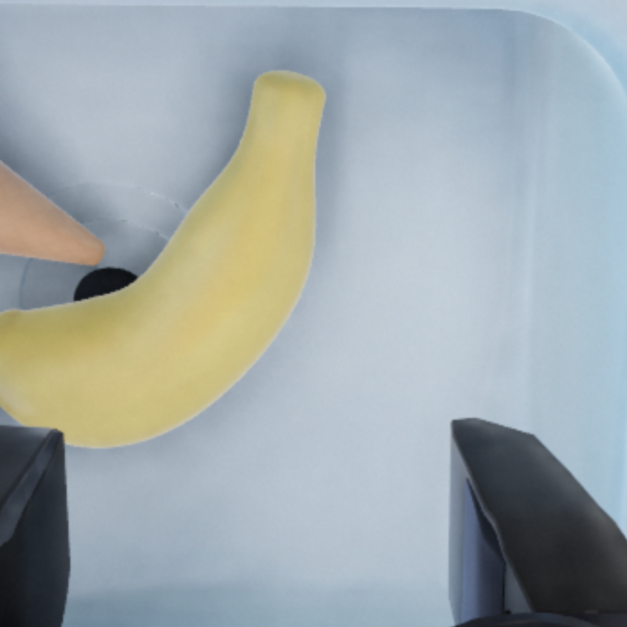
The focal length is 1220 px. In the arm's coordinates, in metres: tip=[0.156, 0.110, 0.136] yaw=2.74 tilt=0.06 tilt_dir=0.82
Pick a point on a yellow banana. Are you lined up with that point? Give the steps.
Yellow banana: at (254, 281)
Where the gripper would land: (284, 280)
Offset right in the image ≈ -0.006 m
Offset up in the image ≈ 0.001 m
Image right, in the arm's axes = (cos(yaw), sin(yaw)) = (cos(2.74), sin(2.74)) = (-0.920, 0.391)
Image up, in the arm's axes = (-sin(yaw), cos(yaw)) = (-0.391, -0.920)
Move = offset right · image right + offset up · image up = -0.006 · (-0.920, 0.391) + 0.001 · (-0.391, -0.920) = (0.005, -0.003) m
Target = tip + move = (0.156, 0.110) + (0.005, -0.003) = (0.161, 0.107) m
Distance to move = √(0.005² + (-0.003)²) = 0.006 m
Lined up (within 0.02 m)? 0.006 < 0.02, so yes
